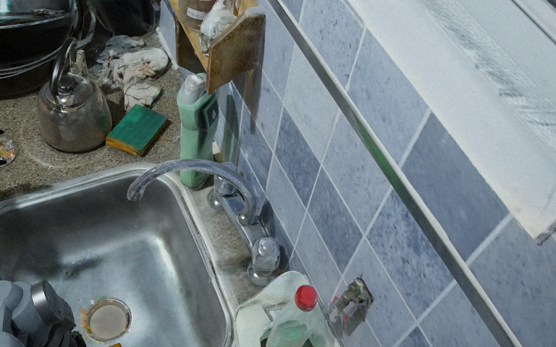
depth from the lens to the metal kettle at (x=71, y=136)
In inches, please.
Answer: The metal kettle at (x=71, y=136) has a depth from the camera of 40.8 inches.
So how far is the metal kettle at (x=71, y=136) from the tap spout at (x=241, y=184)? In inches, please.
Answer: The actual distance between the metal kettle at (x=71, y=136) and the tap spout at (x=241, y=184) is close to 14.8 inches.
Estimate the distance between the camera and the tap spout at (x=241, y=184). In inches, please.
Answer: The camera is separated from the tap spout at (x=241, y=184) by 34.1 inches.
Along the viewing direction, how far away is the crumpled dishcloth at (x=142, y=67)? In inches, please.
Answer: The crumpled dishcloth at (x=142, y=67) appears at a camera distance of 46.5 inches.
